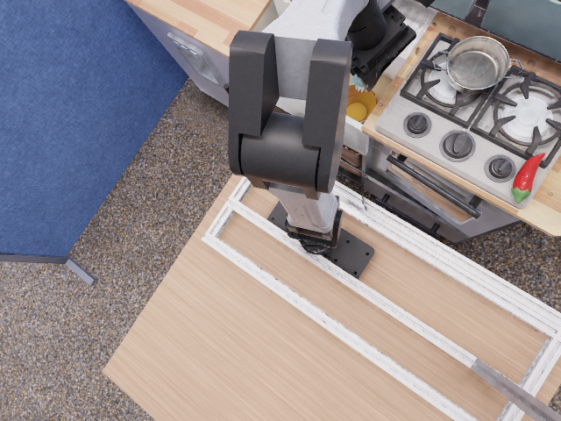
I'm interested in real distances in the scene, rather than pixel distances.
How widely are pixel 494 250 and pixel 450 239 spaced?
140 mm

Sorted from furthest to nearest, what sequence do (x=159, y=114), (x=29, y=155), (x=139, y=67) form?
(x=159, y=114)
(x=139, y=67)
(x=29, y=155)

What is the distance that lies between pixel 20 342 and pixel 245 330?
3.779 feet

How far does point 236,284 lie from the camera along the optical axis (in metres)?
0.718

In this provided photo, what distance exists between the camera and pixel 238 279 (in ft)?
2.358

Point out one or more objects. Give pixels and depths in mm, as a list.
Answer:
- silver metal pot (472, 67): 666 mm
- stove knob (461, 148): 644 mm
- red pepper (527, 169): 619 mm
- oven door (448, 231): 1038 mm

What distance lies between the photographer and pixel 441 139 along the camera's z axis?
67.3cm

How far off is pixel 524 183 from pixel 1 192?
121.6 centimetres

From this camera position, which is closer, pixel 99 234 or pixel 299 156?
pixel 299 156

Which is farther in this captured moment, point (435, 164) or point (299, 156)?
point (435, 164)

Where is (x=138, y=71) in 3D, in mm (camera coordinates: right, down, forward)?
(-445, -434, 1175)

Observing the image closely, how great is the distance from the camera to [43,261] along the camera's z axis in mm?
1278

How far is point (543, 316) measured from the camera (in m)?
0.592

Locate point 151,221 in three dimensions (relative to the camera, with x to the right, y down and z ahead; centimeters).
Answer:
(-46.7, 4.0, 136.0)

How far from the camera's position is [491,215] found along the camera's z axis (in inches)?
29.11

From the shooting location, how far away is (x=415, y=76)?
70.1 cm

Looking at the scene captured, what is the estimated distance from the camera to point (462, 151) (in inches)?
25.69

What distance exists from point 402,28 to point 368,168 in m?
0.533
